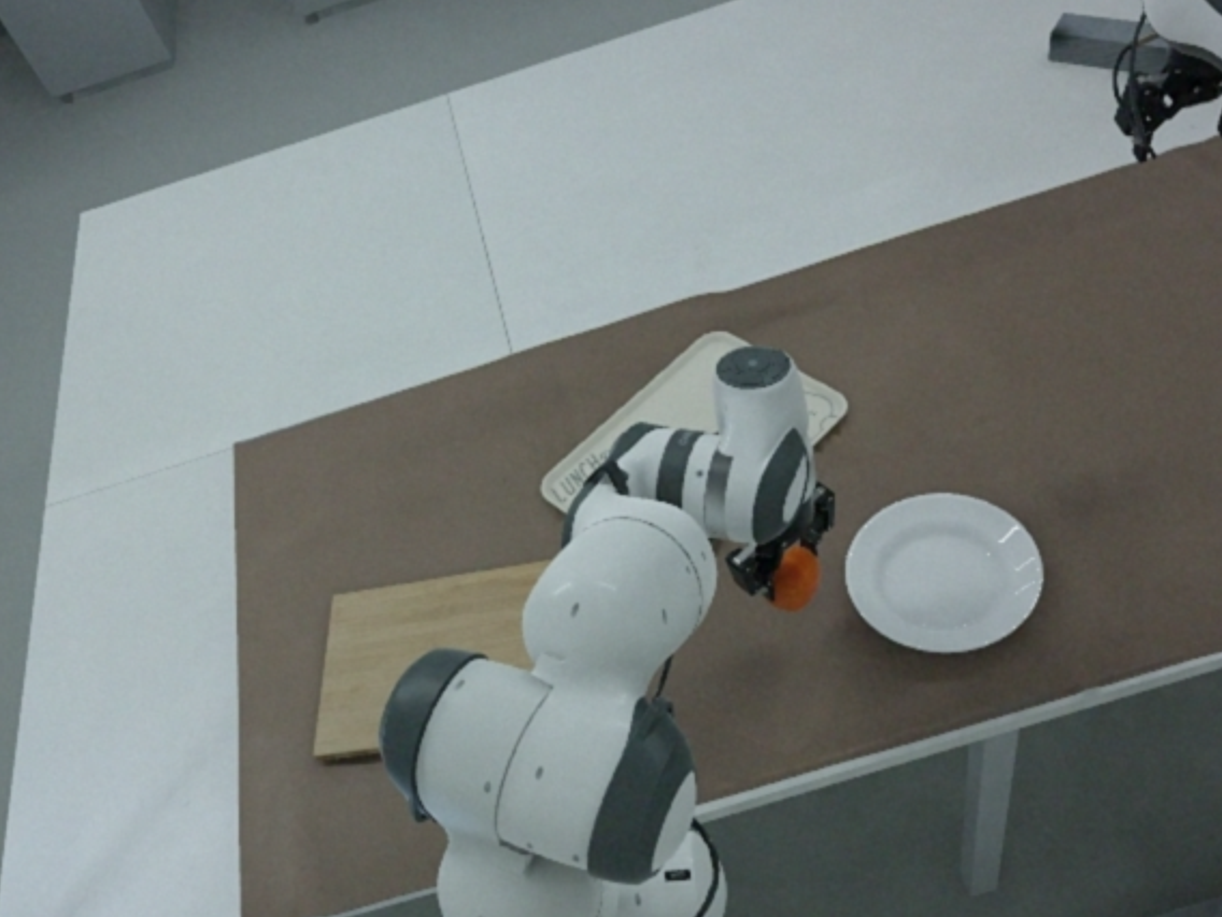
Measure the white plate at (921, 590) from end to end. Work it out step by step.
Actual size: about 22.4 cm
Opposite edges: (846, 572), (1043, 572)
Size in pixels = 1043 - 846 = 197 px
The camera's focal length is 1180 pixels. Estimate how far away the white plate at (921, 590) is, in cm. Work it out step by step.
Distance from the camera = focal length * actual size / size in pixels = 1180 * 22.4 / 197 = 134.2 cm
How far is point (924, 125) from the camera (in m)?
1.94
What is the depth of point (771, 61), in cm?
214.2
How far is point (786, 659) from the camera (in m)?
1.41
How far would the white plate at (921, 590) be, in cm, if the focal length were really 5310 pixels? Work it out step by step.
Distance from the camera = focal length * actual size / size in pixels = 5310 * 22.4 / 197 = 603.8 cm
